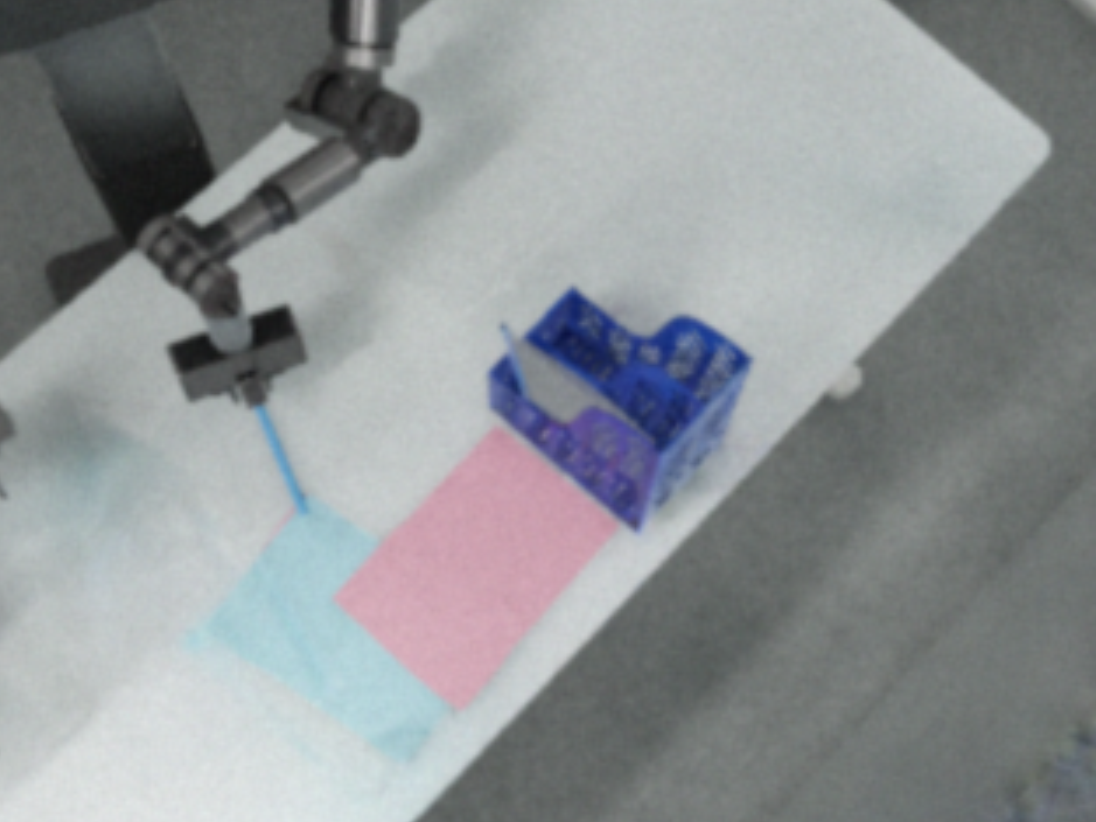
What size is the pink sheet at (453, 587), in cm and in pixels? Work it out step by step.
Real size ~ 30.7 cm
Opposite edges: (394, 657), (549, 477)
Apparent size = sqrt((549 - 394)**2 + (657 - 477)**2) = 238 px
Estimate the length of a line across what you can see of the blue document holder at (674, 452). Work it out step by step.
Real size ~ 27.7 cm
Opposite edges: (543, 316), (708, 457)
Apparent size = sqrt((708 - 543)**2 + (457 - 316)**2) = 217 px
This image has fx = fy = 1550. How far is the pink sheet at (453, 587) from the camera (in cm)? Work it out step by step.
Depth = focal length * real size / apparent size = 1550 * 30.7 / 238 = 199.9 cm
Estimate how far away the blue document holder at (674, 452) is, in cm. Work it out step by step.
Depth = focal length * real size / apparent size = 1550 * 27.7 / 217 = 197.9 cm
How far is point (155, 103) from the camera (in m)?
2.005
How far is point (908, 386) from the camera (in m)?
2.970
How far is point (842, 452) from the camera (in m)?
2.916
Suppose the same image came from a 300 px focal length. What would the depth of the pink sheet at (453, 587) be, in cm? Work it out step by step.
Depth = focal length * real size / apparent size = 300 * 30.7 / 238 = 38.7 cm
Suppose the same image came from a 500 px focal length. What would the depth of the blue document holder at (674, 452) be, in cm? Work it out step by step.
Depth = focal length * real size / apparent size = 500 * 27.7 / 217 = 63.8 cm
